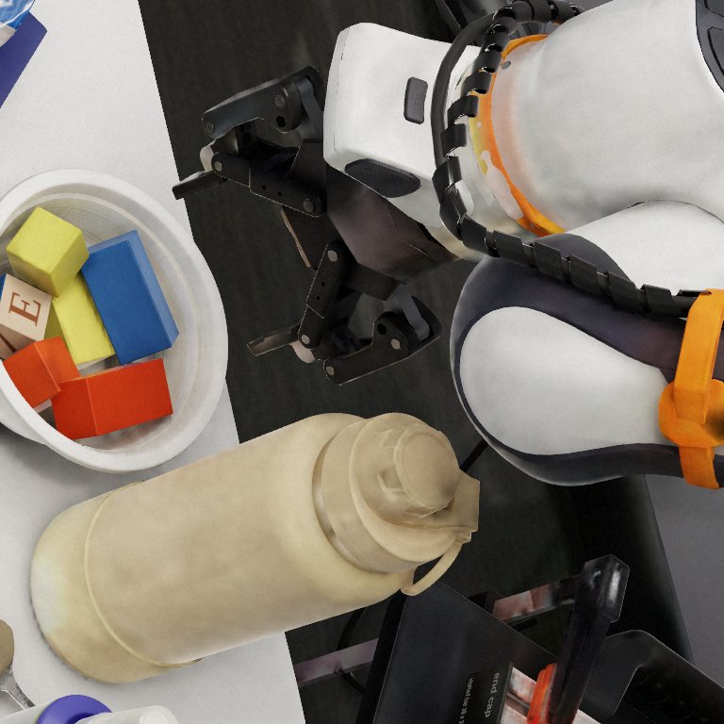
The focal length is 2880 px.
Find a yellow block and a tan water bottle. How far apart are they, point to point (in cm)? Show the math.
Yellow block: at (45, 266), depth ~ 141.5 cm
Tan water bottle: at (159, 613), depth ~ 136.6 cm
Offset across the image ~ 17.6 cm
Depth offset = 141.5 - 136.6 = 4.9 cm
Distance = sqrt(offset across the image**2 + depth offset**2) = sqrt(17.6**2 + 4.9**2) = 18.3 cm
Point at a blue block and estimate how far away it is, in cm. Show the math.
Pixel: (132, 309)
Opposite edges: (104, 240), (151, 354)
Size in pixels = sqrt((151 - 104)**2 + (354 - 240)**2) = 123 px
True size ~ 6.3 cm
Distance from the camera = focal length * true size / size in pixels = 2880 * 6.3 / 123 = 147.5 cm
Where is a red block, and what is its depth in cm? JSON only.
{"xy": [88, 414], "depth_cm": 141.0}
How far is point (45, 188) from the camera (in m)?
1.427
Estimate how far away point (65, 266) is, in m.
1.426
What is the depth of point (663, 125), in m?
1.159
